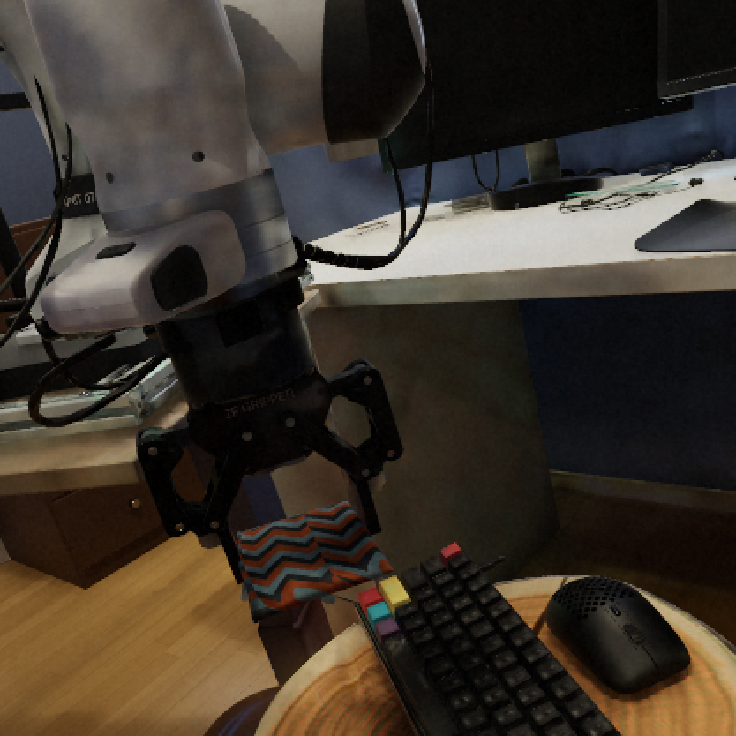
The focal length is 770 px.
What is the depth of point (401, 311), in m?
1.31
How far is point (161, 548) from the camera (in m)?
2.18
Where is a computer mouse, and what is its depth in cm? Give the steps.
Position in the image: (604, 609)
Edges: (586, 665), (649, 602)
Apparent size = sqrt((649 - 586)^2 + (665 - 602)^2) = 89 px
Physical size: about 6.3 cm
Depth = focal length * physical size / apparent size = 770 * 6.3 / 89 = 54.5 cm
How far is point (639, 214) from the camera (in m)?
1.05
